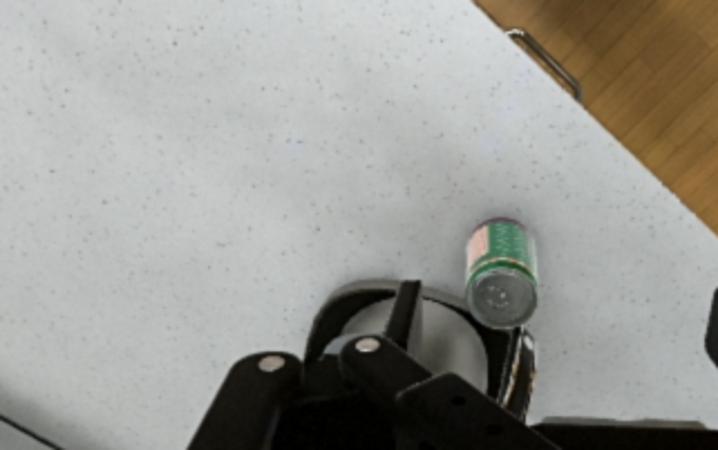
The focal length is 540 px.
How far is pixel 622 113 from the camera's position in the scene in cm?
119.1

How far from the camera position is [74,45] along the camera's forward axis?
18.53 inches

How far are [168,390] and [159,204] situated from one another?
0.683 ft

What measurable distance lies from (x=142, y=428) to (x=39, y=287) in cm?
18.0

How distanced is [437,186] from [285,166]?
0.418 feet

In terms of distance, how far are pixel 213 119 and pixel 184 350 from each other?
0.786 feet

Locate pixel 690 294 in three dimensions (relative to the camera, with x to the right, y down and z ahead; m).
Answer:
(0.299, 0.063, 0.421)

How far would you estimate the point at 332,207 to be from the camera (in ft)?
1.550

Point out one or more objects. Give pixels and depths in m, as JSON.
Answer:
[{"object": "green can", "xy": [493, 254], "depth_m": 0.377}]

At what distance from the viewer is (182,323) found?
1.841 feet

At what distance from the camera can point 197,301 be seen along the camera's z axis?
546 millimetres

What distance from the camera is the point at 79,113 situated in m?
0.494

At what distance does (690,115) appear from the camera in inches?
45.29

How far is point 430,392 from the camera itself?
3.56 inches

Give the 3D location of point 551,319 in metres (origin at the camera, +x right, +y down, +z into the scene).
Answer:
(0.184, 0.088, 0.464)
